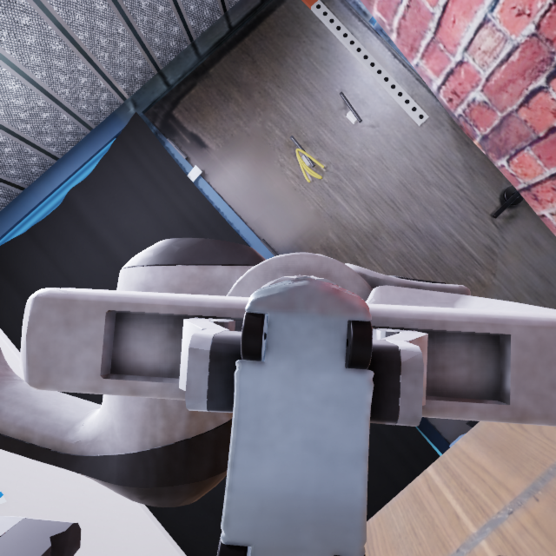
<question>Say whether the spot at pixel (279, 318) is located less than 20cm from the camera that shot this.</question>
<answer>Yes</answer>
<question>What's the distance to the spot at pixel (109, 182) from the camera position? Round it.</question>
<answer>185cm</answer>
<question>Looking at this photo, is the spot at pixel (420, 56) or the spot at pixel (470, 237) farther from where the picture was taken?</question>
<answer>The spot at pixel (470, 237)</answer>
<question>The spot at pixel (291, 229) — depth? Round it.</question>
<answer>189cm</answer>
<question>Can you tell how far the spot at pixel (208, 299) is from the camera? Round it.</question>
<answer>14cm</answer>
